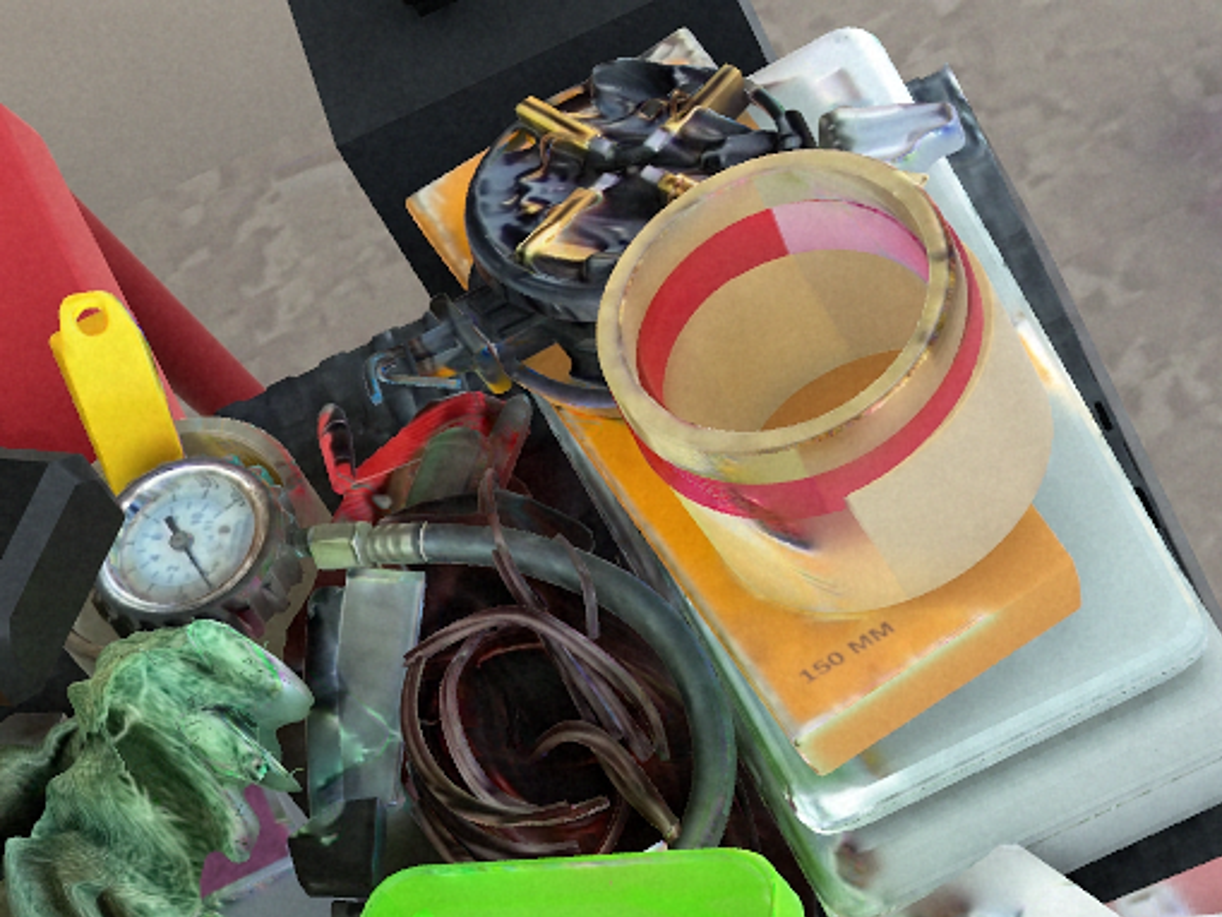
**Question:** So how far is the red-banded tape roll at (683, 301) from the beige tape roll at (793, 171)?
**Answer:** Going straight from the red-banded tape roll at (683, 301) to the beige tape roll at (793, 171) covers 4.6 cm.

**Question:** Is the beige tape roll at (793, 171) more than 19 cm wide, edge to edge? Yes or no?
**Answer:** No.

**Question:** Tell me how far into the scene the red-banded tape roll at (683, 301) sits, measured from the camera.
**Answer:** In camera coordinates, the red-banded tape roll at (683, 301) has a depth of 106.5 cm.

